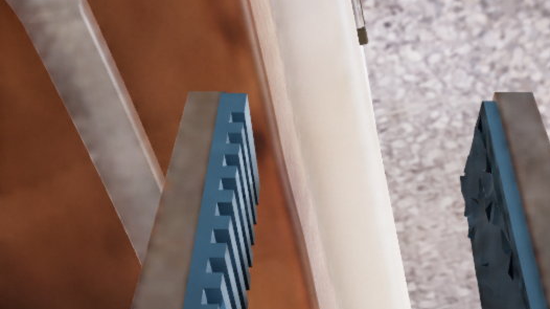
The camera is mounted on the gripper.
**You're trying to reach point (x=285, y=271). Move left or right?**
Left

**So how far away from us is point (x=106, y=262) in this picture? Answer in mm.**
Approx. 181 mm

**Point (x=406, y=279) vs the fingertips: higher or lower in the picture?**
Lower

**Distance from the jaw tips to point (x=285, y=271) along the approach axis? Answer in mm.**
Approx. 23 mm

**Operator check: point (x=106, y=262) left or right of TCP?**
Left

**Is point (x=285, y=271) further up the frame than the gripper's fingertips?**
No

